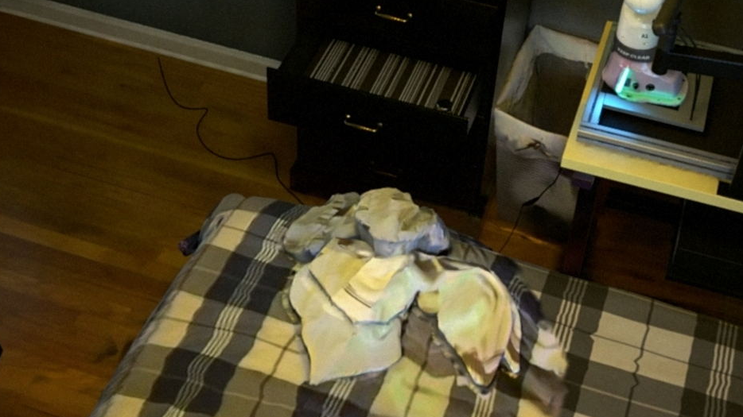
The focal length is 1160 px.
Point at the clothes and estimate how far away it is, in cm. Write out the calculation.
Position in the image: (352, 258)
Edge pixels: (291, 286), (506, 288)
Size in pixels = sqrt((506 - 291)**2 + (288 - 286)**2) = 215 px
Physical size ~ 51.7 cm
Depth = focal length * physical size / size in pixels = 1160 * 51.7 / 215 = 278.9 cm
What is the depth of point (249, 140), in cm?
408.9
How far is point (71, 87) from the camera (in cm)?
422.6
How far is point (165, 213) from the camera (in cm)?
379.6
